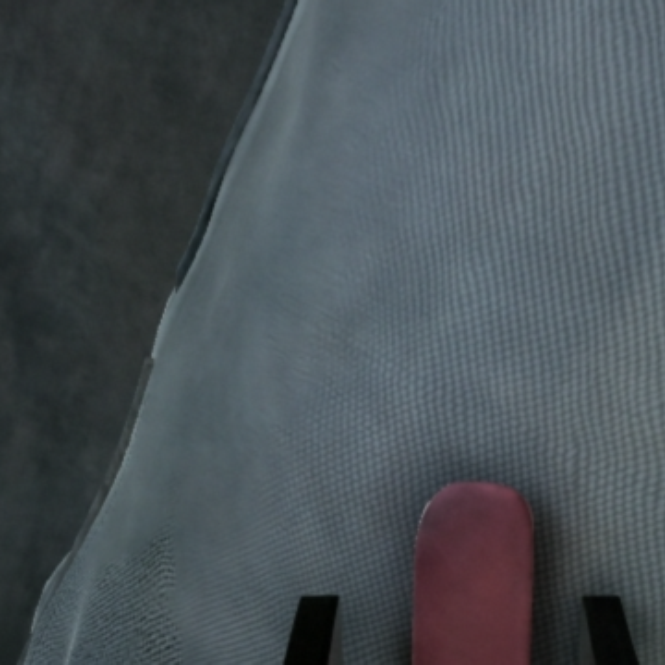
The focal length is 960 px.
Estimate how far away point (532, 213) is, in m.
0.163
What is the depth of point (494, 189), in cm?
16.6
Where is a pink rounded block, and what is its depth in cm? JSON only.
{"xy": [490, 595], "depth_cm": 16.6}
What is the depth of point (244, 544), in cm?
19.4
